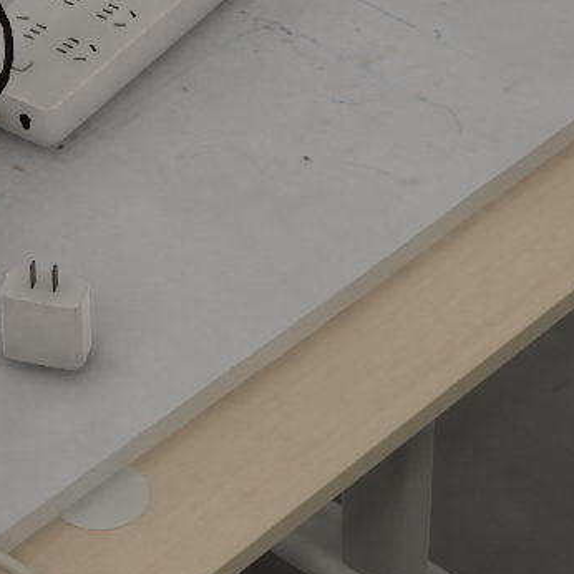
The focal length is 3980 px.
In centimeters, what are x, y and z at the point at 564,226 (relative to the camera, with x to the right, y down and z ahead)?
(16.6, -3.6, 238.4)

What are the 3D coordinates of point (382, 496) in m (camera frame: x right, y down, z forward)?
(0.069, 0.152, 2.885)

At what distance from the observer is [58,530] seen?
7.164ft

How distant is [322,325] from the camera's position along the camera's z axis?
2.31 metres

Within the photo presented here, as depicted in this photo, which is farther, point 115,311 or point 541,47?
point 541,47

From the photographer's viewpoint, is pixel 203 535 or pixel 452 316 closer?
pixel 203 535

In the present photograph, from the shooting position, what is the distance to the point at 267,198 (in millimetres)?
2375

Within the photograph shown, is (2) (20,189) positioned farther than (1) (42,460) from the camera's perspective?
Yes

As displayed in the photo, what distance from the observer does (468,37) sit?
8.190ft

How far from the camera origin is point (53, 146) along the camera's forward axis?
241.0 cm

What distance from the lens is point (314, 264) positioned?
232.9 centimetres

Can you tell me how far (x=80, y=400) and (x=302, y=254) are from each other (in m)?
0.18

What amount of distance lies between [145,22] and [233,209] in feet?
0.52

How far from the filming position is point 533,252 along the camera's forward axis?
236.5 cm

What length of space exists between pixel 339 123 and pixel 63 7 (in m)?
0.19

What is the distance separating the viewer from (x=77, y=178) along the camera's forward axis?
7.833 ft

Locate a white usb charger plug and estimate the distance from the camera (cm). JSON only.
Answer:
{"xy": [37, 325], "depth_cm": 223.7}

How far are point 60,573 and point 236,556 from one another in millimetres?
96
